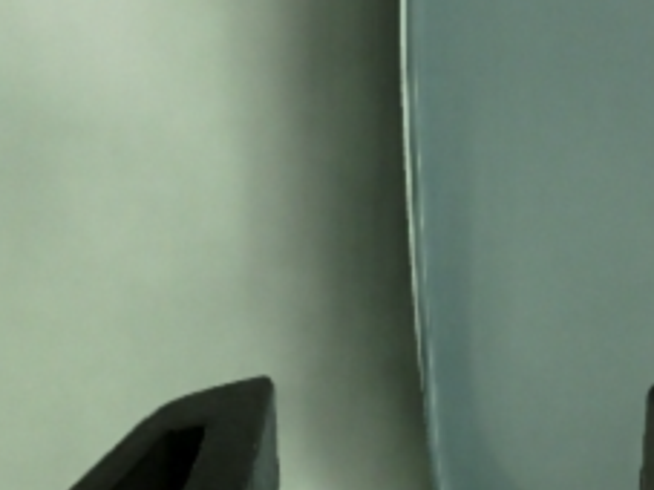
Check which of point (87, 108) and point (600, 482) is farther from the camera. point (600, 482)
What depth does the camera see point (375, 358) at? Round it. 14 centimetres
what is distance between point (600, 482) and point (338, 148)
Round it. 6 centimetres
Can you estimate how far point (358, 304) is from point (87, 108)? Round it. 4 centimetres
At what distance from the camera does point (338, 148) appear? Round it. 13 centimetres
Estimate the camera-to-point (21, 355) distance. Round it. 12 centimetres
